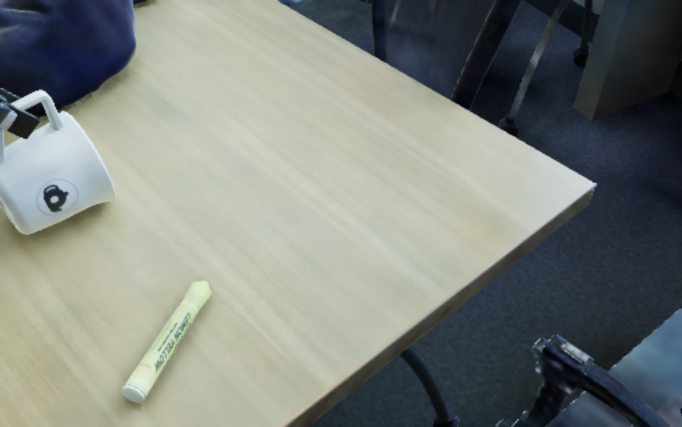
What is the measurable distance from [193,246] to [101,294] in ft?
0.309

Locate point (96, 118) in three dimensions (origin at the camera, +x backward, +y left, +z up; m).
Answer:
(-0.849, 0.275, 0.107)

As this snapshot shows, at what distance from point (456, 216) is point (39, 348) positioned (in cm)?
39.9

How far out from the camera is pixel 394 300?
666 mm

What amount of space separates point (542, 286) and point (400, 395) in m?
0.442

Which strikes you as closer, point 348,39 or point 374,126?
point 374,126

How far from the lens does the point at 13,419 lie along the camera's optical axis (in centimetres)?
56.9

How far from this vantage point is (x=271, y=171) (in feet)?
2.593

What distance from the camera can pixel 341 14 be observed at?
8.349ft

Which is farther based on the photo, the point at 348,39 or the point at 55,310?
the point at 348,39

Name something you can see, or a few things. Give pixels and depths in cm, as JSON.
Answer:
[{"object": "white cup", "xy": [63, 158], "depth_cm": 67.5}, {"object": "yellow cylinder", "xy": [179, 324], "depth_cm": 61.9}, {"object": "chair", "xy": [512, 130], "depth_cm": 203.0}]

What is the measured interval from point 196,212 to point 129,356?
17.5 centimetres

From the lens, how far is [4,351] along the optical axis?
61.4 cm

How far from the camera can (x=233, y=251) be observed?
704 millimetres

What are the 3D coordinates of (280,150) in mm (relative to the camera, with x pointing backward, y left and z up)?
(-817, 66, 69)

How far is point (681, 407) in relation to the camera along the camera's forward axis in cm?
48.9

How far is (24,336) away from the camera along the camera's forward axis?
0.625 m

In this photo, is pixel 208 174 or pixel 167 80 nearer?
pixel 208 174
